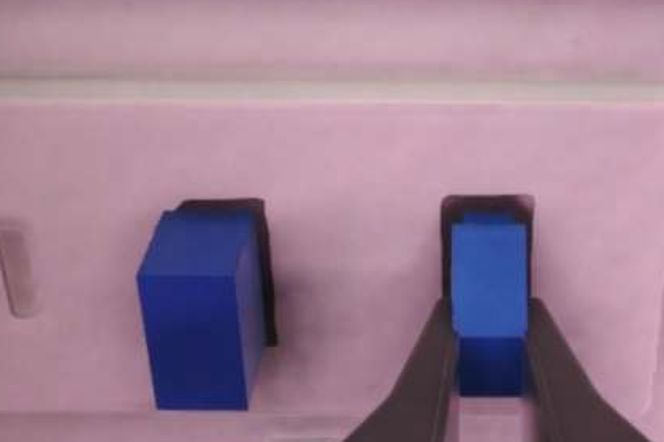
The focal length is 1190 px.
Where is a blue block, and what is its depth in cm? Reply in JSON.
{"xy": [496, 350], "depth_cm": 14.6}
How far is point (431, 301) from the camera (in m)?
0.166
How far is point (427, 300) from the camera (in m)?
0.165
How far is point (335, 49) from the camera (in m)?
0.155
